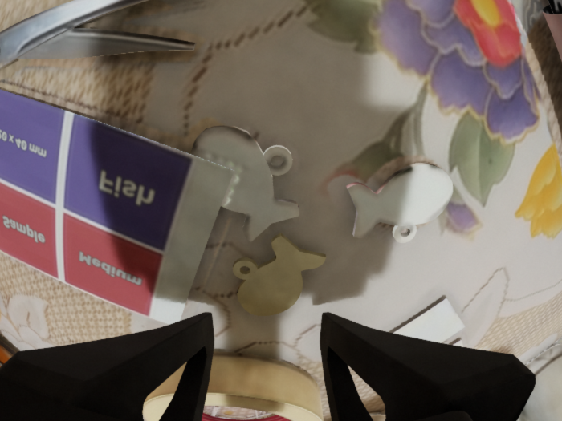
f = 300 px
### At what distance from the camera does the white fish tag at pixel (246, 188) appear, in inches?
3.7 in

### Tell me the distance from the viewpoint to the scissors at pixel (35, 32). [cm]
5.9 cm

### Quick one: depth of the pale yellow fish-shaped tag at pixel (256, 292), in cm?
11.4 cm

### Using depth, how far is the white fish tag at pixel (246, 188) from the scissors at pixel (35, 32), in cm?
9.2 cm

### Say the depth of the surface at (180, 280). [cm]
11.1 cm

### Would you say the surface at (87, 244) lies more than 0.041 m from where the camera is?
yep

